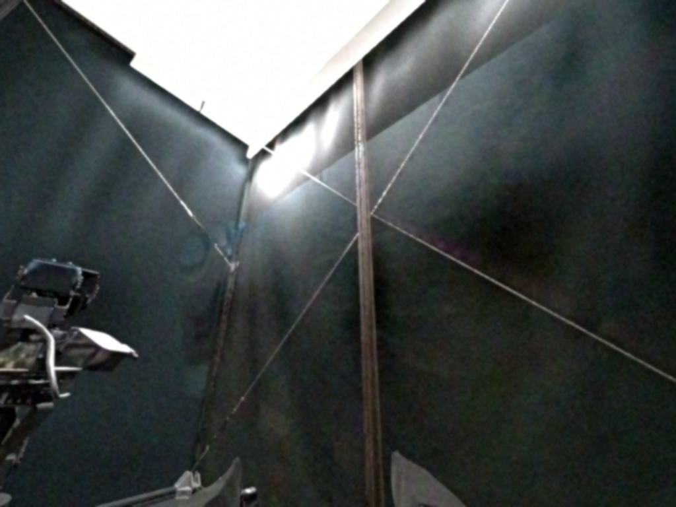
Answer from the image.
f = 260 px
Could you estimate how far the surface at column 33, row 299 is from the fingertips of the gripper? Report lengths in inches. Number only.
=> 16.0
How far are the gripper fingertips from the surface at column 12, row 331? Report lengths in inches. Number only.
=> 16.8
Need the left-right offset of the surface at column 35, row 342 wrt the fingertips. Report lengths in inches. Number only. Positive means right.
=> -13.4
Depth to the surface at column 35, row 342, please. Report lengths in inches. Number only.
=> 11.8
